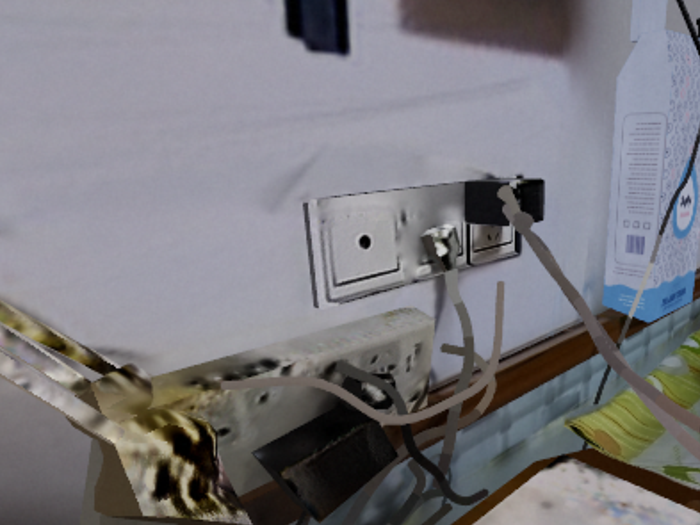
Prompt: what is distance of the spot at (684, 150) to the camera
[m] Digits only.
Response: 0.64

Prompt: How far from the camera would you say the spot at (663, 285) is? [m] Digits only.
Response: 0.66

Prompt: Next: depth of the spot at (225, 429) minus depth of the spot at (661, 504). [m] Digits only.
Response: 0.08

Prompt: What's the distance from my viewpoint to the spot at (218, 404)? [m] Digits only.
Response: 0.36

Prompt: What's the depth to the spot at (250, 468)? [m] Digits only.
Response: 0.39

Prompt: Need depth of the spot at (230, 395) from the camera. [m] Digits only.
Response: 0.36

